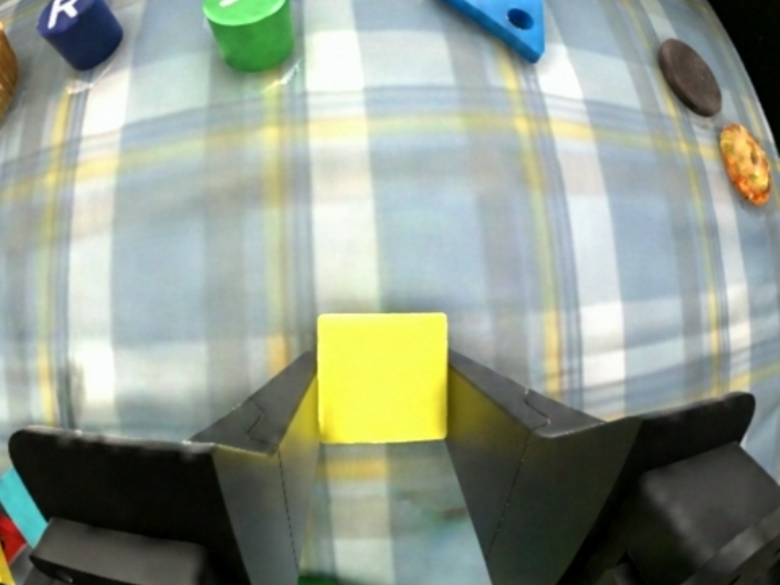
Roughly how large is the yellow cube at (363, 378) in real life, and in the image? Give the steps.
Physical size ≈ 3.0 cm
Endpoints: (319, 379), (447, 377)
Size in the image = √((447 - 319)² + (379 - 377)²) = 128 px
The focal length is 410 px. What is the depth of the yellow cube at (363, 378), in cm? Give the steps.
Depth = focal length × physical size / size in the image = 410 × 3.0 / 128 = 9.6 cm
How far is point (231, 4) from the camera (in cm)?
10.0
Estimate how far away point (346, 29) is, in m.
0.131
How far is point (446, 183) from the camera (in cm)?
12.7
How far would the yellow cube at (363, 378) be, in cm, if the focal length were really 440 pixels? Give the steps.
Depth = focal length × physical size / size in the image = 440 × 3.0 / 128 = 10.3 cm
